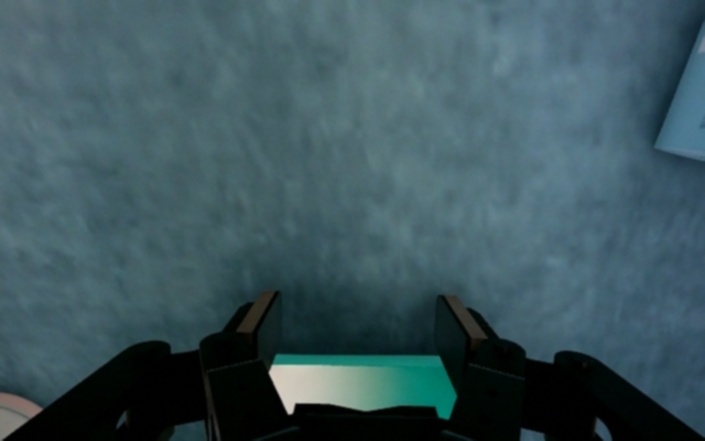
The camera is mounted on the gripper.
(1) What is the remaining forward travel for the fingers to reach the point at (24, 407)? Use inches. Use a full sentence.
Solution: Ignoring sideways offset, the point at (24, 407) is ahead of the fingertips along the approach axis by 0.4 inches.
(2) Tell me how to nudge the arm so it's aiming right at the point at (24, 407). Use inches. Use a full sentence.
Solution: Centering the claw on the point at (24, 407) means moving it 5.9 inches left and 1.9 inches down.
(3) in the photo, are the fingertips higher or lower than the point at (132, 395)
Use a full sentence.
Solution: In the photo, the fingertips appear higher than the point at (132, 395).
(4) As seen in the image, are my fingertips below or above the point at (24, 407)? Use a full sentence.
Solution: In the image, the fingertips are above the point at (24, 407).
